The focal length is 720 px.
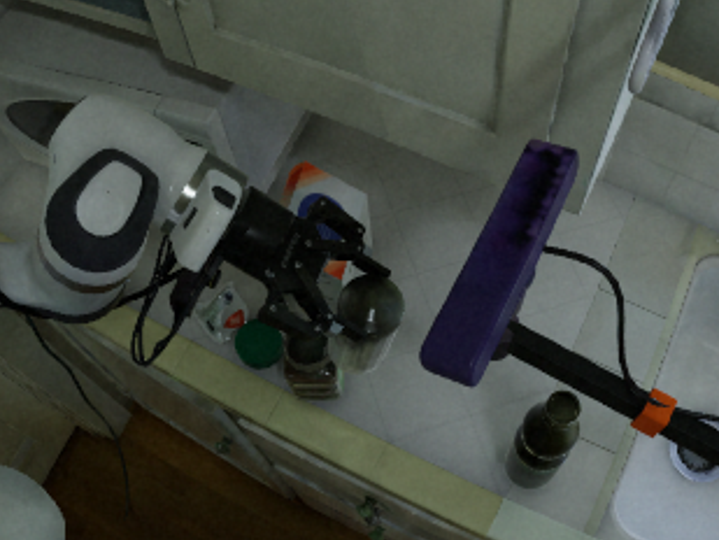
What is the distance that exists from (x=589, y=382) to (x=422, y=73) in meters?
0.292

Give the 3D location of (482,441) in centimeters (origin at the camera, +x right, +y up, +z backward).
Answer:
(15.6, -21.8, -88.5)

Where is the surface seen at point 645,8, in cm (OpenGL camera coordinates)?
(18.1, 17.2, -41.5)

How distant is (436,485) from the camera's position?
85.9cm

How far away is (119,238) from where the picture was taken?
1.829ft

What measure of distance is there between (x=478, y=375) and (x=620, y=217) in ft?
2.360

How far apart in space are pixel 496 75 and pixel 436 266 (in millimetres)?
487

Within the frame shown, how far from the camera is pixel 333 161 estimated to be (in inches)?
43.78

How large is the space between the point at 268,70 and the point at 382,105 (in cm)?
13.2

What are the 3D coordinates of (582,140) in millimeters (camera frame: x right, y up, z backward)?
(179, 106, -553)

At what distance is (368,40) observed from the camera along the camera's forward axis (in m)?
0.593

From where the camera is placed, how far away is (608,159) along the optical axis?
100.9 centimetres

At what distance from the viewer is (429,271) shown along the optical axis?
100.8cm

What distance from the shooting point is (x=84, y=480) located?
5.953 ft

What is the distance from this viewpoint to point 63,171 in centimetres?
57.4

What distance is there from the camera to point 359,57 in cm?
61.9

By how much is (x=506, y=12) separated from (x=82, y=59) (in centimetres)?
64.7
